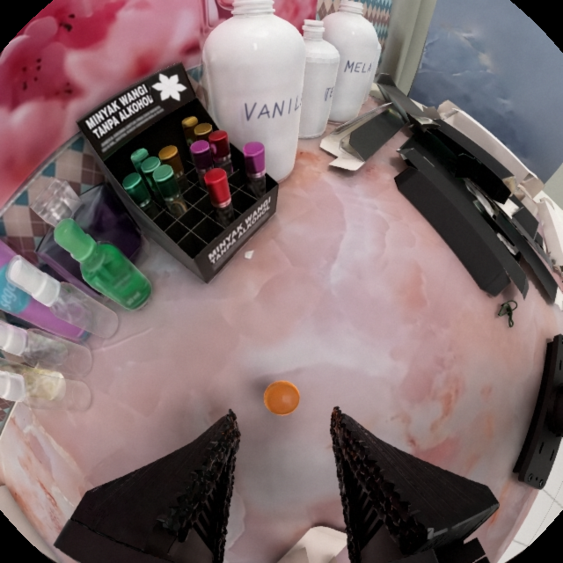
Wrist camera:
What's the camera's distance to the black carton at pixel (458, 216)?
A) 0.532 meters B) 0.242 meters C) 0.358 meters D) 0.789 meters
B)
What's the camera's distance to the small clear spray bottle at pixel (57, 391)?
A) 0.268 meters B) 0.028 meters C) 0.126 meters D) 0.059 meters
C)
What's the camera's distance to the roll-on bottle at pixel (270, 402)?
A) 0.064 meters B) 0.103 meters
B)
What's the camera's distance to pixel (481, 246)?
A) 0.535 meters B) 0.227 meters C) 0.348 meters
B)
